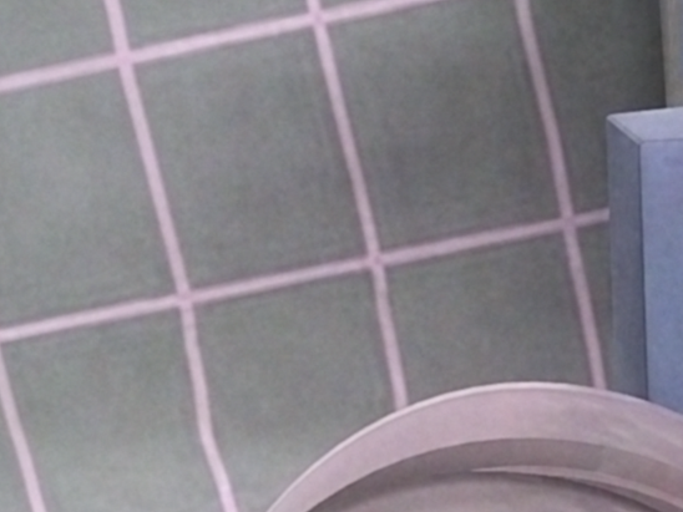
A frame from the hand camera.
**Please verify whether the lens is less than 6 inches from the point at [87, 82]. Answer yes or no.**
no

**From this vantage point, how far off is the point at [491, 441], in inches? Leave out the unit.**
5.1

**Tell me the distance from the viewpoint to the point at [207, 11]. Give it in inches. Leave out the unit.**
12.6

